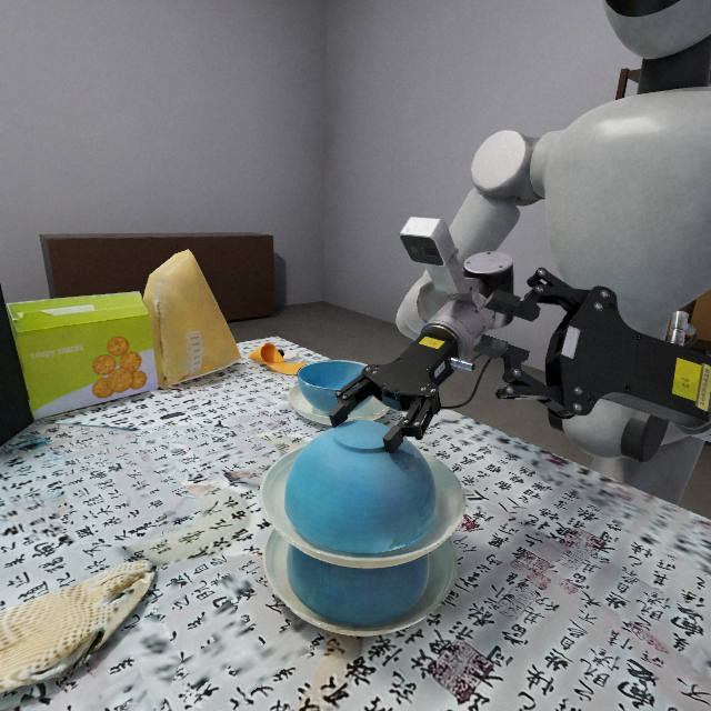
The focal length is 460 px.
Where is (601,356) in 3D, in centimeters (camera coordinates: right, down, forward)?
(15.8, 0.0, 29.5)

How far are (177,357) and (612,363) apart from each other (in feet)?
2.67

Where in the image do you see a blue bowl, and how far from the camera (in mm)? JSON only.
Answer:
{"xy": [367, 513], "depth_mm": 384}

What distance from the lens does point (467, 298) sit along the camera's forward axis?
517 millimetres

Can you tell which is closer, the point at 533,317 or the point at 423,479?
the point at 533,317

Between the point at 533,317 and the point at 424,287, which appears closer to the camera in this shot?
the point at 533,317

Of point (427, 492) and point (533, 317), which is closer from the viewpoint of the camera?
point (533, 317)

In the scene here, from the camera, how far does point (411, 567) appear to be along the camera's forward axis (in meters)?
0.44

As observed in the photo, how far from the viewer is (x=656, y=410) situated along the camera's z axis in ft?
0.98

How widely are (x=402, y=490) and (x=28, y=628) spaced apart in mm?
339

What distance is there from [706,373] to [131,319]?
0.86 meters

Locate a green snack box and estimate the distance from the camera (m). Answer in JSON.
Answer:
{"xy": [107, 362], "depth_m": 0.843}

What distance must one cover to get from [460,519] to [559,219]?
1.536 feet

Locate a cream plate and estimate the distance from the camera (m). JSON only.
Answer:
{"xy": [436, 593], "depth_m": 0.450}

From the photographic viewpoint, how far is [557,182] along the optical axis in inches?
25.82

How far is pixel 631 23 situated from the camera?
21.33 inches

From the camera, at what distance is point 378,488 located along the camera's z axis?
0.39 meters

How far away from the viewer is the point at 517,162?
73.5 centimetres

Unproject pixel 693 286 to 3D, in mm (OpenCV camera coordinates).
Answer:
(428, -88, 581)

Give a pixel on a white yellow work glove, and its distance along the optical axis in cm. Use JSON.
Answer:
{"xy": [50, 618], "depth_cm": 39.8}

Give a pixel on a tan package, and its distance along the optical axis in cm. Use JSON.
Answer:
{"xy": [198, 350], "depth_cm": 94.2}

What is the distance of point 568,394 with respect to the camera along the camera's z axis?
11.35 inches
